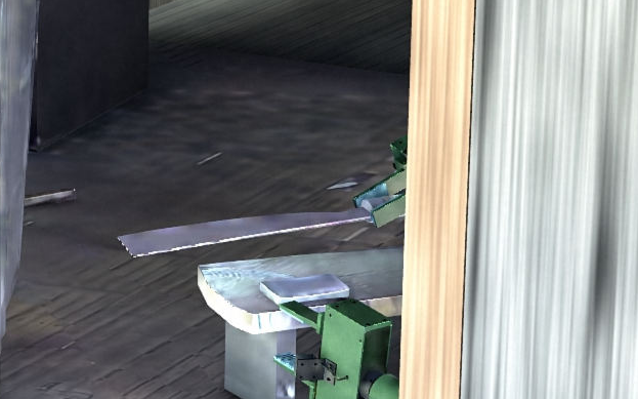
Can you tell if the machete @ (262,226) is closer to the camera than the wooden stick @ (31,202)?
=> Yes
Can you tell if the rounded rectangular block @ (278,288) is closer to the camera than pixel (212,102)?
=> Yes
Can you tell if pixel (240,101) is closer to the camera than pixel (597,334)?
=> No
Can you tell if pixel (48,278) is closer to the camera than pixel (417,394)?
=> No
